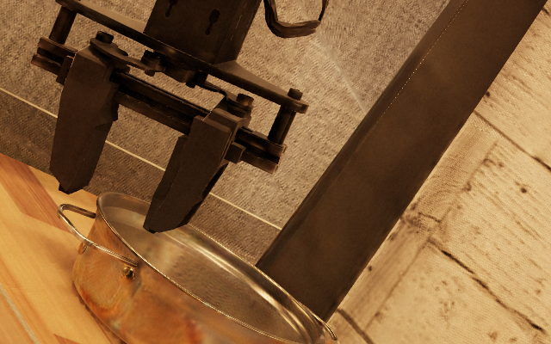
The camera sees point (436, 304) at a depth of 72.7 cm.
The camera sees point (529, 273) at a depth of 69.6 cm.
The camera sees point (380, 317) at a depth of 75.0 cm.
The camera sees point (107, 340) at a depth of 59.4 cm.
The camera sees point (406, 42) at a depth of 85.7 cm.
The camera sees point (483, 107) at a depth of 75.1 cm.
